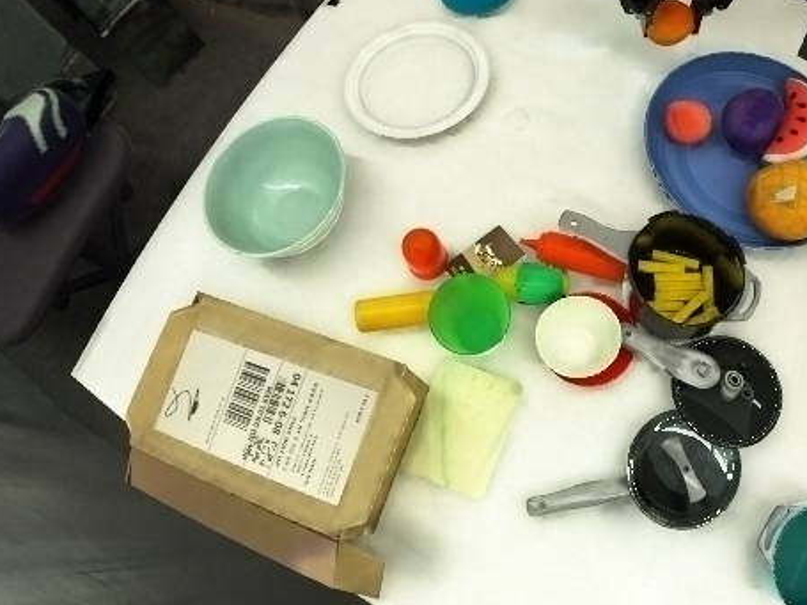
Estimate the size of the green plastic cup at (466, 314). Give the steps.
Actual span ≈ 8.0 cm
Endpoints: (427, 314), (510, 314)
Span in pixels = 510 − 427 = 83 px
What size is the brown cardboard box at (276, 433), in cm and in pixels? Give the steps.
Actual span ≈ 20.9 cm
Endpoints: (239, 542), (313, 331)
Span in pixels = √((313 − 239)² + (542 − 331)²) = 224 px
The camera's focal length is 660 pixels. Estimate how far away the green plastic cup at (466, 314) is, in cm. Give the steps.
Depth = focal length × actual span ÷ span in pixels = 660 × 8.0 ÷ 83 = 63.6 cm
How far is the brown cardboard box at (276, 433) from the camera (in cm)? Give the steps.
Depth = focal length × actual span ÷ span in pixels = 660 × 20.9 ÷ 224 = 61.6 cm
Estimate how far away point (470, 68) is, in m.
0.748
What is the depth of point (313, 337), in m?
0.593
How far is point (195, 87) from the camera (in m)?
1.796
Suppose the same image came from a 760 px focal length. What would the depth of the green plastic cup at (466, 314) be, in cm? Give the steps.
Depth = focal length × actual span ÷ span in pixels = 760 × 8.0 ÷ 83 = 73.3 cm
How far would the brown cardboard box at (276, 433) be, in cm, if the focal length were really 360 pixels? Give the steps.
Depth = focal length × actual span ÷ span in pixels = 360 × 20.9 ÷ 224 = 33.6 cm
